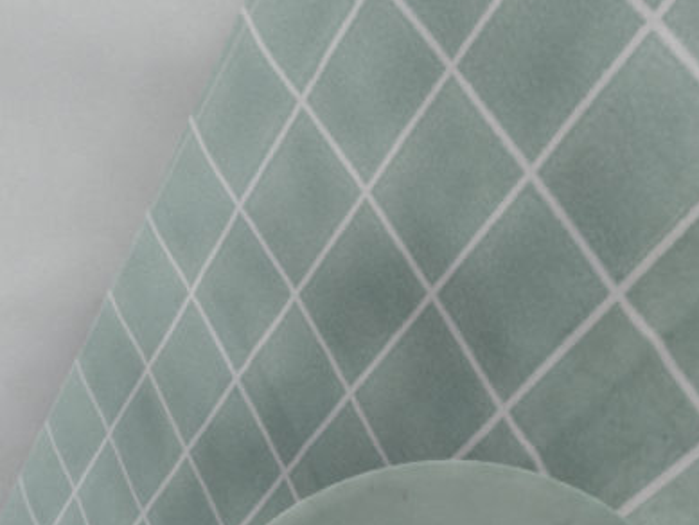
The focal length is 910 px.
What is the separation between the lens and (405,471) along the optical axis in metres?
0.116

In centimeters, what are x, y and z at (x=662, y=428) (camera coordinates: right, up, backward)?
(7.0, -3.7, -19.6)

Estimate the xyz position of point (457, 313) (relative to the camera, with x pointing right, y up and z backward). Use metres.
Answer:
(0.029, -0.014, -0.244)

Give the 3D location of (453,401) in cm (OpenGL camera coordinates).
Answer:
(2.9, -3.8, -24.6)

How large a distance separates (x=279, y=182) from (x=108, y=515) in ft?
0.618

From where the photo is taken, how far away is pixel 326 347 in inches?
11.33

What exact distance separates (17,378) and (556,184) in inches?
11.34

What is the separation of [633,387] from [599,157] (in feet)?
0.177

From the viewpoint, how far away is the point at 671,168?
0.193 meters

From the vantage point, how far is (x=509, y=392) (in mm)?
230

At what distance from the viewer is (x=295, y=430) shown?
0.988 feet

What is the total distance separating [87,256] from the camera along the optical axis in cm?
37.8

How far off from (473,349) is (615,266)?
0.166 ft

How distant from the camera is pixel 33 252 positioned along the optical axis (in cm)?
36.2

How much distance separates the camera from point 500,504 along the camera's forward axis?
111mm

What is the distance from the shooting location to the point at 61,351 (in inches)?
16.54
